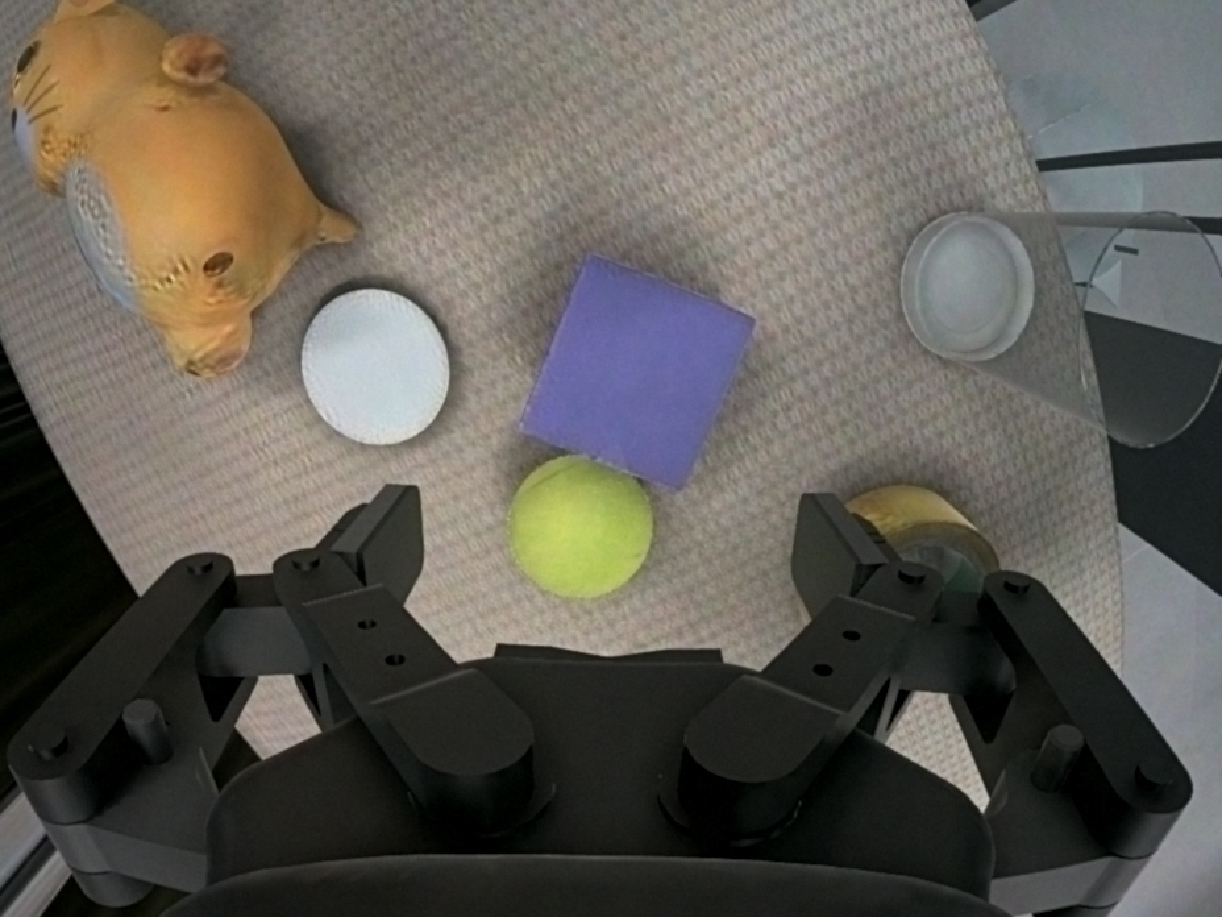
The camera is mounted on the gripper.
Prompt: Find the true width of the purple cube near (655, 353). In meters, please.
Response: 0.068 m.

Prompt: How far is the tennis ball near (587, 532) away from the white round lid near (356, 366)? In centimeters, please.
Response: 13.8 cm.

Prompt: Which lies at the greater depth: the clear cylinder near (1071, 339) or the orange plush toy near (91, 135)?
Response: The orange plush toy.

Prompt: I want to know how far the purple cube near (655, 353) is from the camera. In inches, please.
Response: 9.6 in.

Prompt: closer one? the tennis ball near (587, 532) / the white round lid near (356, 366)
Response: The tennis ball.

